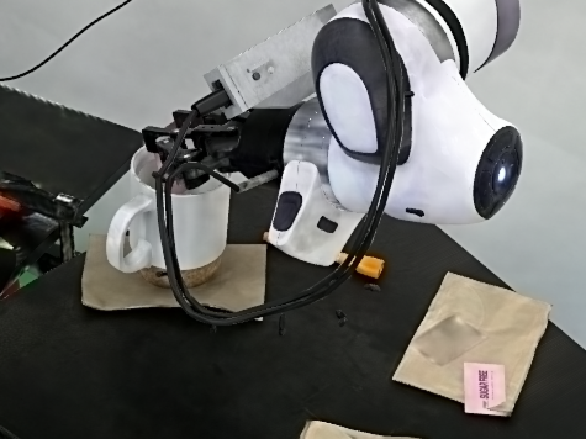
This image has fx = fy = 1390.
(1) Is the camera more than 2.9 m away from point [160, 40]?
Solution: No.
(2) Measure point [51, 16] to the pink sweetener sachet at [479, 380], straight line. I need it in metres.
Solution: Around 1.37 m.
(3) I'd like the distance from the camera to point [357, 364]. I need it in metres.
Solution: Around 1.22 m.
